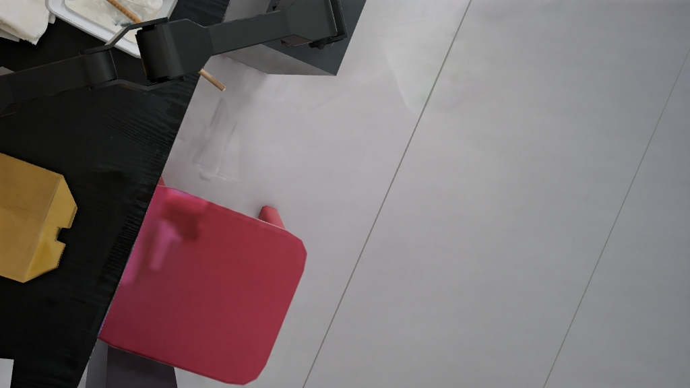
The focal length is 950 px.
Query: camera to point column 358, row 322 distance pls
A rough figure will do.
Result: Approximately 2.3 m.
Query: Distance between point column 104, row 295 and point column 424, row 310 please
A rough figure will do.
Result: roughly 1.1 m
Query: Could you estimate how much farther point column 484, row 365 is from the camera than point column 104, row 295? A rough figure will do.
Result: Around 1.0 m deeper.
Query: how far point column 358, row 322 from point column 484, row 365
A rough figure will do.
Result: Around 0.4 m.
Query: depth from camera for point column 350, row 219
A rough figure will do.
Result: 2.3 m.
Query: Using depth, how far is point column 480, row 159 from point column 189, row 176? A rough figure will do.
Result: Just about 0.7 m.
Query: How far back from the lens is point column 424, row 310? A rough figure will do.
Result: It's roughly 2.4 m from the lens.
